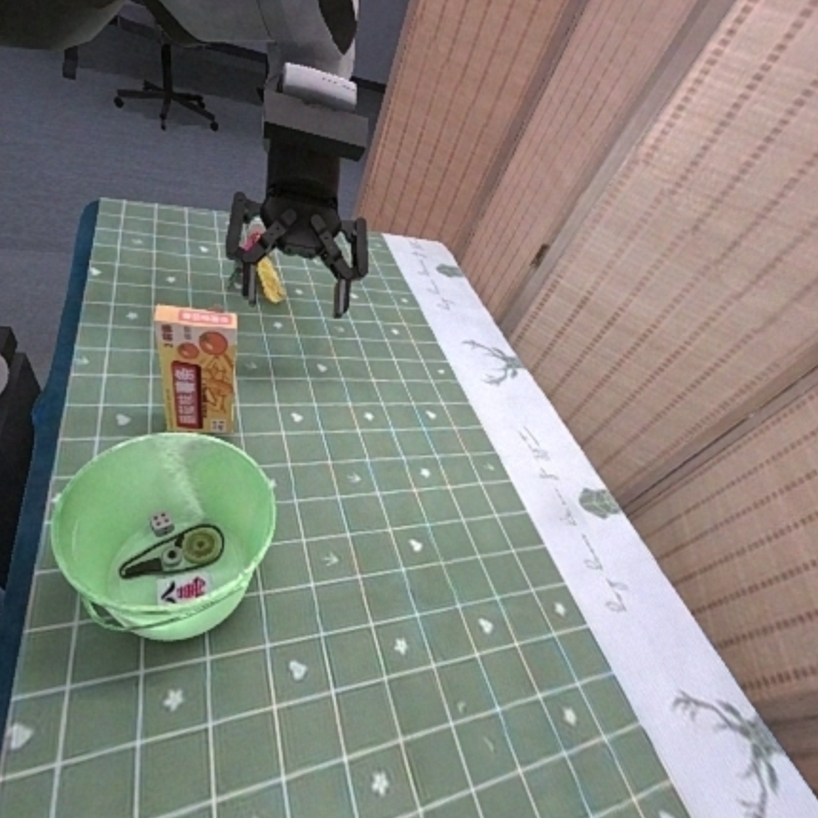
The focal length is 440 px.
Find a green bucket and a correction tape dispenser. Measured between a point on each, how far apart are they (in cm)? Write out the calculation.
Green bucket: at (228, 494), depth ≈ 40.5 cm
Correction tape dispenser: at (158, 557), depth ≈ 38.8 cm
Gap across the image ≈ 7.8 cm
Depth gap = 40.5 - 38.8 = 1.7 cm
Total distance = √(gap across the image² + depth gap²) = √(7.8² + 1.7²) = 8.0 cm
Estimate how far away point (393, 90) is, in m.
1.293
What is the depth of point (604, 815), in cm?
36.8
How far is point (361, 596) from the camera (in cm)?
43.2
